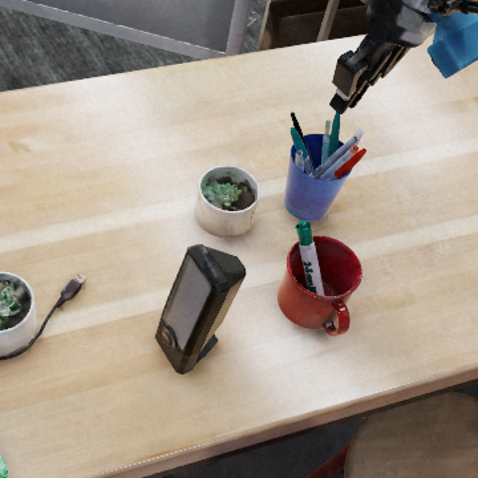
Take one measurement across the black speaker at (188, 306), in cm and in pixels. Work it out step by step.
Real size ~ 6.7 cm
Edges: (167, 298), (222, 321)
Size in pixels = sqrt((222 - 167)**2 + (321 - 298)**2) = 60 px
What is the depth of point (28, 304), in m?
0.899
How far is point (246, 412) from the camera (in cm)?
89.0
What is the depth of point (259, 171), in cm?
110.7
